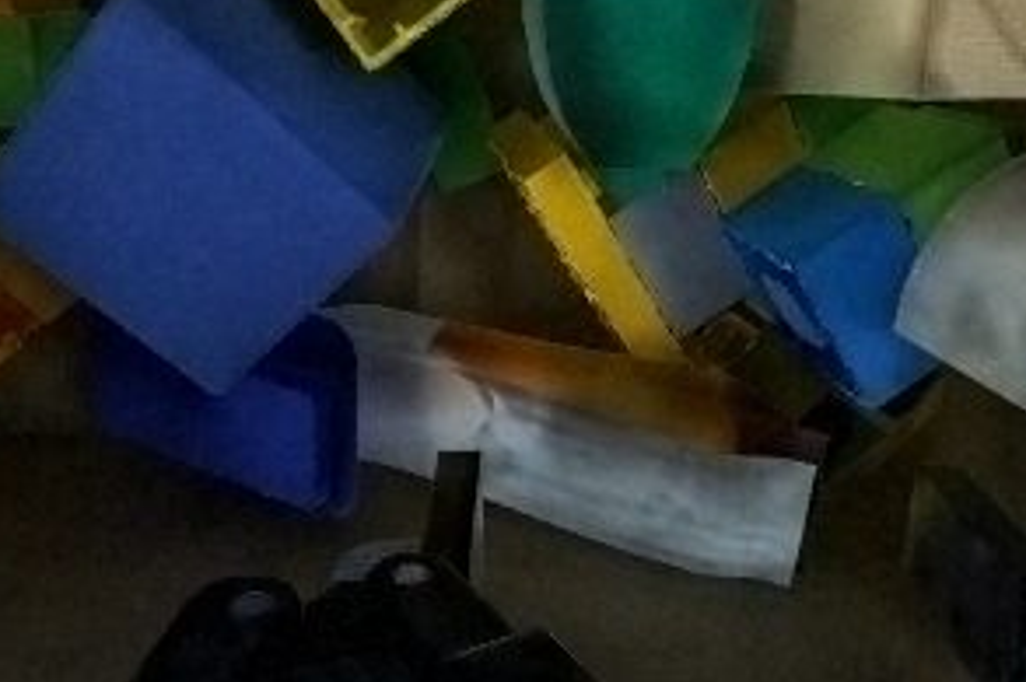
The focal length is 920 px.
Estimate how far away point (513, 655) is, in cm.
9.2
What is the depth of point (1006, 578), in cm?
12.3
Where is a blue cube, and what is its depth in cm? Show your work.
Pixel: (229, 92)
Endpoints: (79, 42), (367, 260)
Size in pixels = √((367 - 79)² + (260 - 42)²) = 361 px
Physical size ≈ 5.1 cm
Depth = focal length × physical size / size in pixels = 920 × 5.1 / 361 = 13.0 cm
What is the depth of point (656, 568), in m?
0.18
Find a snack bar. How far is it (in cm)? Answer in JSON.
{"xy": [642, 484], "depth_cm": 17.6}
